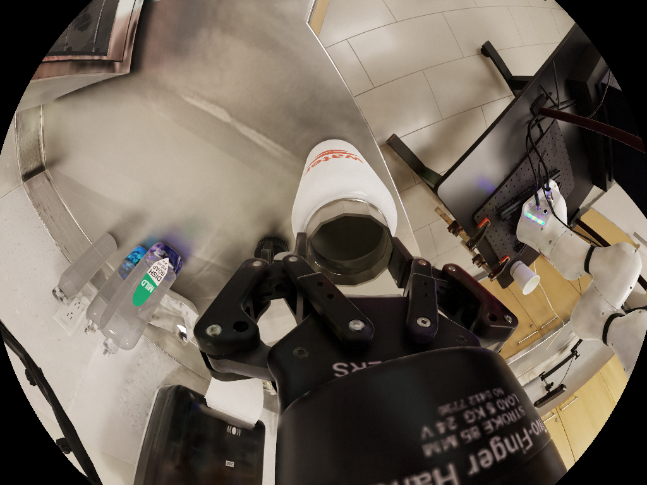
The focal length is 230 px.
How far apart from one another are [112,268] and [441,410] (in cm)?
76.6

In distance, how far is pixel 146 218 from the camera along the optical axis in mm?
397

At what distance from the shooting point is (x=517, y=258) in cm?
64.1

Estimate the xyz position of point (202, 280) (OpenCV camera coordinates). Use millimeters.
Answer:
(-287, 91, 492)

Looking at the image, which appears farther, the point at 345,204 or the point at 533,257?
the point at 533,257

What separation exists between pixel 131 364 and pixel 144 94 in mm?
637

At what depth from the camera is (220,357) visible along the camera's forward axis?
69 millimetres

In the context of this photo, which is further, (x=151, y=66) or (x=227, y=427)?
(x=227, y=427)

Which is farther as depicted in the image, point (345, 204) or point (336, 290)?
point (345, 204)

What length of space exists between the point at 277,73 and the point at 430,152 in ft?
3.75

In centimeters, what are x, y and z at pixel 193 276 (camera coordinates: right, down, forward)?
(-30.9, 8.0, 48.4)

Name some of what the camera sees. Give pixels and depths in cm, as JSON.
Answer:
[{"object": "dish soap bottle", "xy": [138, 296], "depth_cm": 30.9}, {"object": "white water bottle", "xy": [338, 176], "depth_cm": 16.4}]

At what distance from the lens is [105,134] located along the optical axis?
0.29 m

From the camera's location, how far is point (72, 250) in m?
0.35

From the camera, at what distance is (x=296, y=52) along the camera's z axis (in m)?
0.26

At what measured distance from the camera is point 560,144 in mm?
399

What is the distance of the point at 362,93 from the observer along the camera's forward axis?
3.239 feet

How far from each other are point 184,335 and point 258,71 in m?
0.67
